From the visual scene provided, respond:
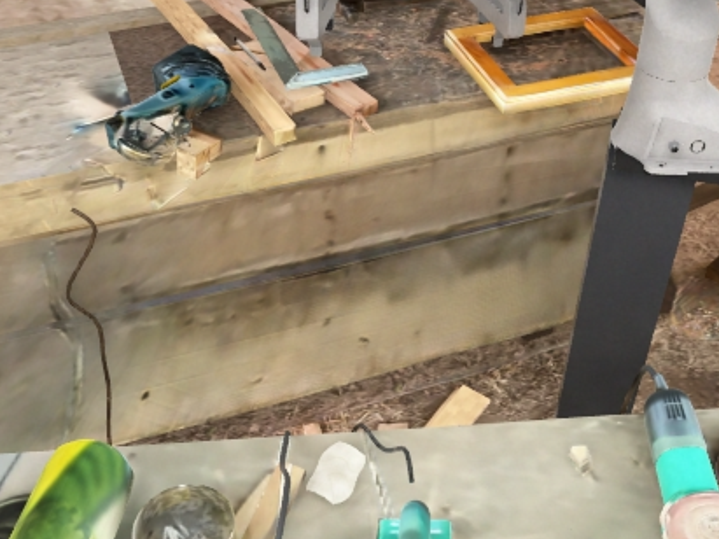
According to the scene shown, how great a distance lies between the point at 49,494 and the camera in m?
0.96

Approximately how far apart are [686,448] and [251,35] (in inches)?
44.88

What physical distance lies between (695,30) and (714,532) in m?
0.75

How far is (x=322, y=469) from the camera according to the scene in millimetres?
1083

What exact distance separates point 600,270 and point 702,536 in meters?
0.75

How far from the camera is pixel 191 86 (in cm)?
152.0

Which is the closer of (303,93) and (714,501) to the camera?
(714,501)

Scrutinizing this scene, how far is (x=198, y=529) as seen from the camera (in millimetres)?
1006

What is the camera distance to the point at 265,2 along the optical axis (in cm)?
190.8

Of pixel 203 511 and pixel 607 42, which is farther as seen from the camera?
pixel 607 42

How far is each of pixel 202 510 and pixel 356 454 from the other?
190 mm

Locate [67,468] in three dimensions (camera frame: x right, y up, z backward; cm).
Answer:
(-30.7, -20.9, -98.1)

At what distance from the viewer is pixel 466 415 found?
2.09 m

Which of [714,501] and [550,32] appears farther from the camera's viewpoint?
[550,32]

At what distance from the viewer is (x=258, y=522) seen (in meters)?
1.02

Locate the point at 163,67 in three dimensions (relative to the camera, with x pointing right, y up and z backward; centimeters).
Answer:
(-32.8, 33.9, -156.3)

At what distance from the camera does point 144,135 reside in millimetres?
1465
